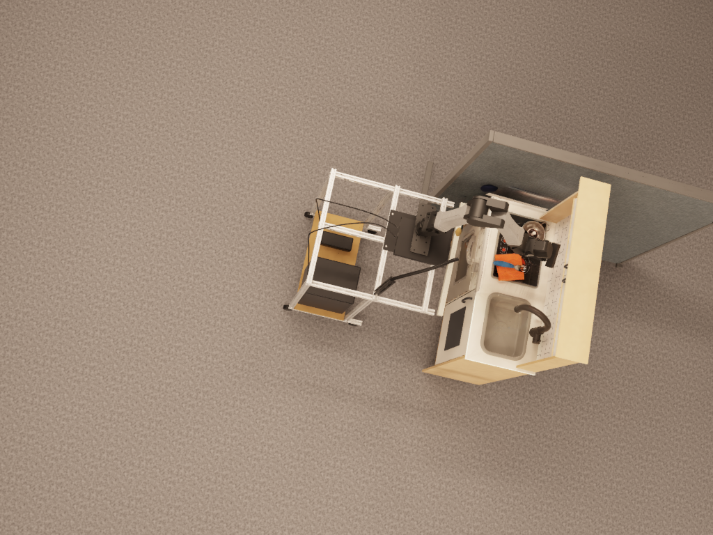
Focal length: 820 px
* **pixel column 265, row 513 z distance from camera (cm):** 343
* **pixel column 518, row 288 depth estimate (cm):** 317
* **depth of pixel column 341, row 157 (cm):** 383
